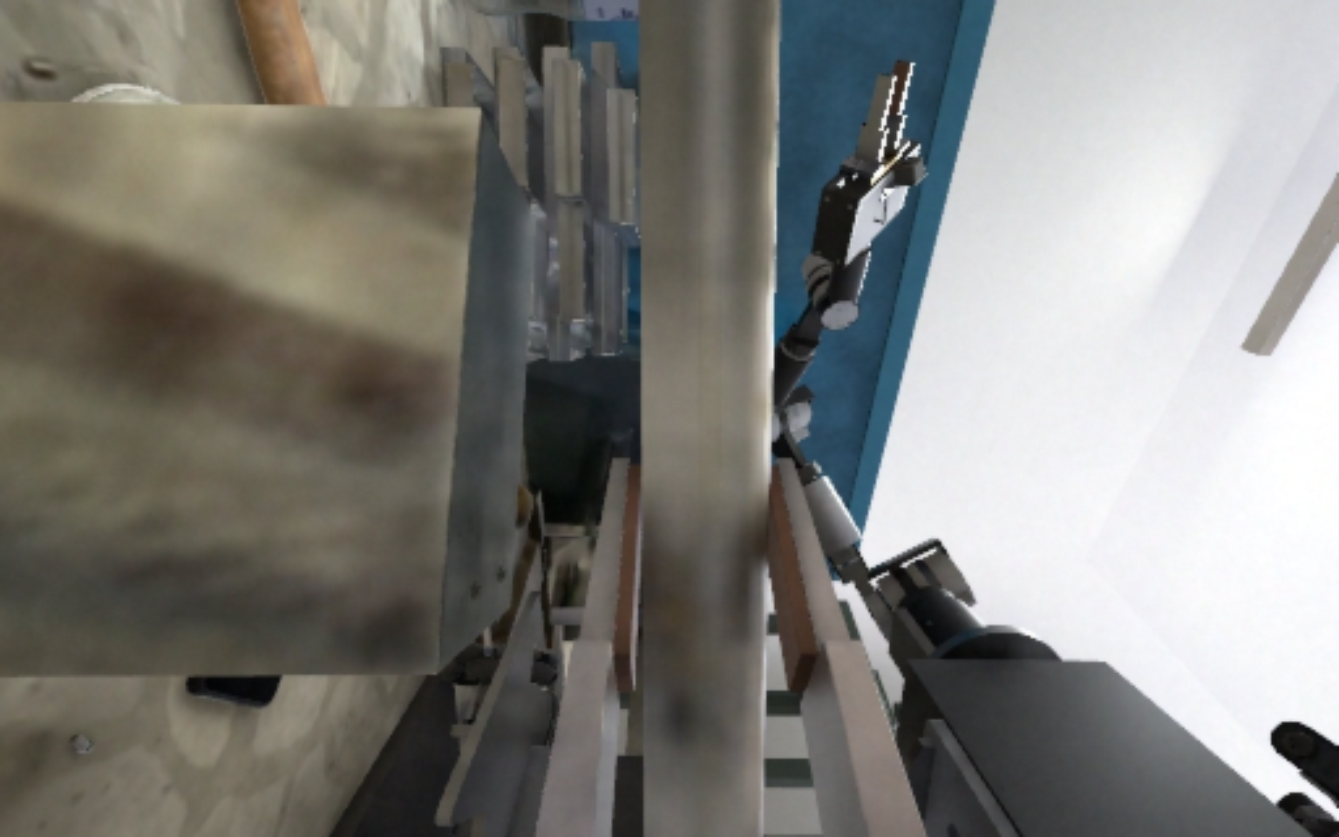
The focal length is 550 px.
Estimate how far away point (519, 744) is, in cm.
53.5
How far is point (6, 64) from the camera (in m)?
0.22
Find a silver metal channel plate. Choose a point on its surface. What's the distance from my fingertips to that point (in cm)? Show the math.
Where the fingertips would meet: at (701, 485), depth ≈ 13.3 cm
Silver metal channel plate: at (723, 563), depth ≈ 12.4 cm
Forward = object depth - fingertip depth = 12.4 - 13.3 = -0.9 cm
Right of the fingertips ≈ 0.4 cm
Down from the fingertips ≈ 1.7 cm
Total distance = sqrt(forward^2 + right^2 + down^2) = sqrt((-0.9)^2 + 0.4^2 + 1.7^2) = 2.0 cm
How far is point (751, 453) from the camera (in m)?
0.12
